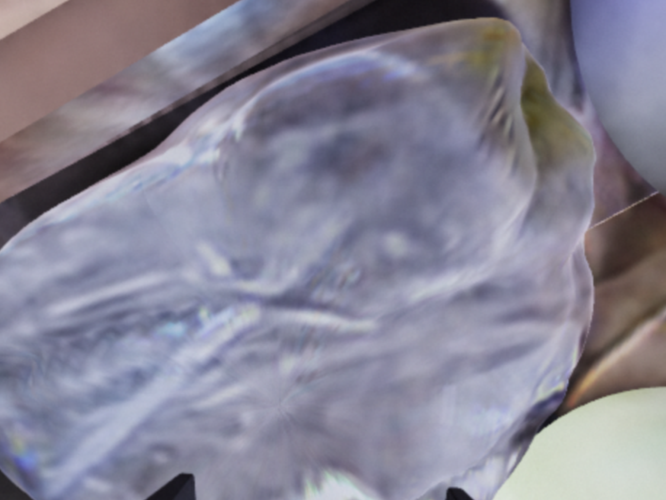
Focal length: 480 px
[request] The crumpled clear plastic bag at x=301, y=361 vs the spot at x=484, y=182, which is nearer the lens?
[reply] the spot at x=484, y=182
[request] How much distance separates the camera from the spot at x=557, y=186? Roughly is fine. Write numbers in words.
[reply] seven inches
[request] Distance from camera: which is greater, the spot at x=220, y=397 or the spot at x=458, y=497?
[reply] the spot at x=220, y=397
